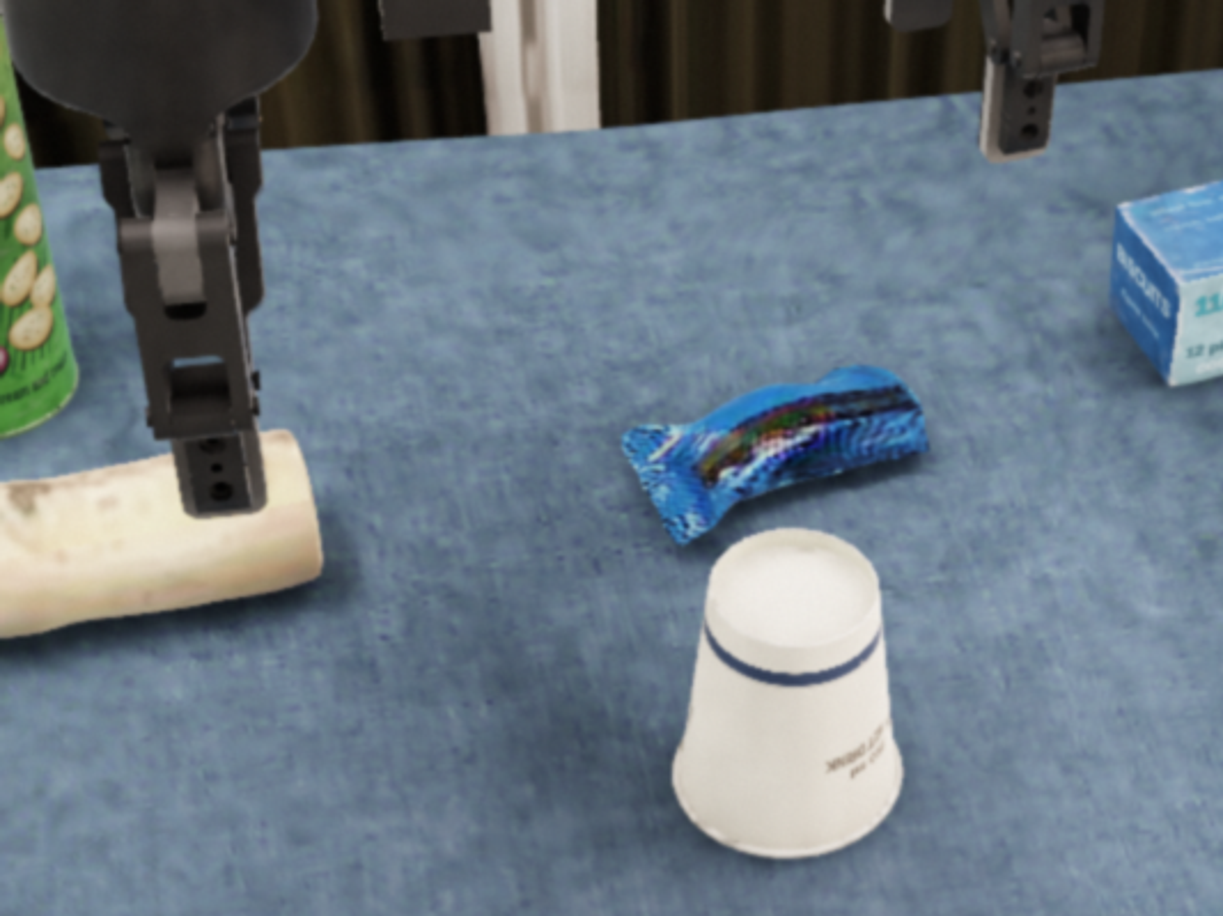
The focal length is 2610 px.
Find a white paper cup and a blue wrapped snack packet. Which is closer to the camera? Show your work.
White paper cup: at (788, 632), depth ≈ 80.2 cm
Blue wrapped snack packet: at (854, 405), depth ≈ 97.9 cm
Compare the depths: 80.2 < 97.9
Answer: white paper cup
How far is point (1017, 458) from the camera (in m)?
0.984
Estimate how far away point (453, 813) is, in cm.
84.9
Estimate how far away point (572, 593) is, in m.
0.927
